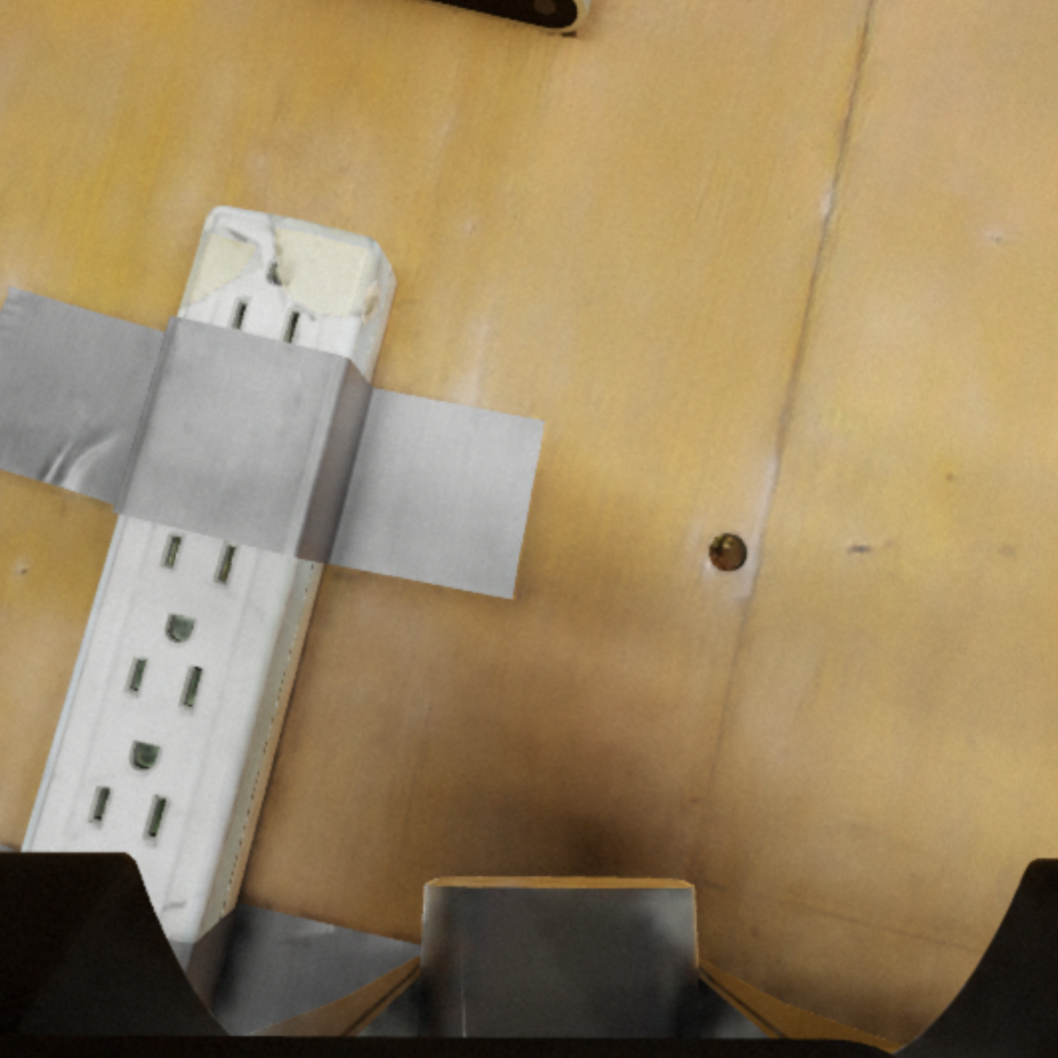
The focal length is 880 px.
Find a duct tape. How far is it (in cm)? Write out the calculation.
Pixel: (252, 444)
Opposite edges: (228, 540), (276, 339)
Apparent size = √((276 - 228)² + (540 - 339)²) = 207 px
True size ≈ 4.7 cm
Distance from the camera = focal length · true size / apparent size = 880 · 4.7 / 207 = 20.0 cm
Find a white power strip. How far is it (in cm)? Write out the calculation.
Pixel: (194, 747)
Opposite edges: (63, 703), (273, 758)
Apparent size = √((273 - 63)² + (758 - 703)²) = 217 px
True size ≈ 4.7 cm
Distance from the camera = focal length · true size / apparent size = 880 · 4.7 / 217 = 19.1 cm
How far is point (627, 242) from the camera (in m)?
0.237
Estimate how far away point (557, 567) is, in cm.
22.5
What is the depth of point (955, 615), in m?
0.222
